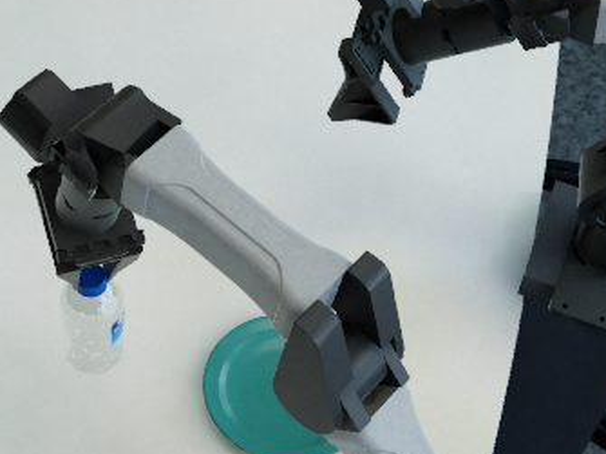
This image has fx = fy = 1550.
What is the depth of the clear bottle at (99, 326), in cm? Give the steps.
Real span ≈ 5.9 cm
Edges: (63, 329), (124, 325)
Span in pixels = √((124 - 63)² + (329 - 325)²) = 61 px
Depth = focal length · real span / span in pixels = 1550 · 5.9 / 61 = 149.9 cm
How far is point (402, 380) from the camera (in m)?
1.212
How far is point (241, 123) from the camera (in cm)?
178.4
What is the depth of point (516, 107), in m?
1.825
